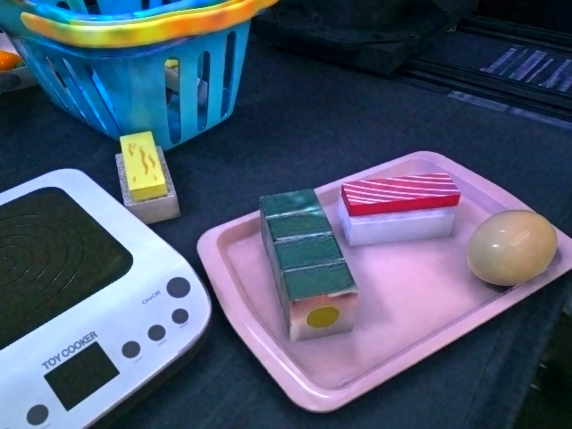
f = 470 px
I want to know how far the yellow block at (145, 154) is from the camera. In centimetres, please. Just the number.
35.8
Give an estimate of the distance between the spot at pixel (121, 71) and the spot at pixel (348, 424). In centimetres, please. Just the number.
27.5
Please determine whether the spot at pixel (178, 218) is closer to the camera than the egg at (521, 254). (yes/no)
no
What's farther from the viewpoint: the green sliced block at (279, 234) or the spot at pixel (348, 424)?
green sliced block at (279, 234)
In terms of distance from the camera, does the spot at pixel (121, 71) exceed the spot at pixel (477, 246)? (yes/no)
yes
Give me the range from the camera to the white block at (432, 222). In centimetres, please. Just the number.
31.7
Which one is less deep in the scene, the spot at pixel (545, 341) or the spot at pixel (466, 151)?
spot at pixel (545, 341)
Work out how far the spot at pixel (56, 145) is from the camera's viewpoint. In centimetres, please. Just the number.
43.1
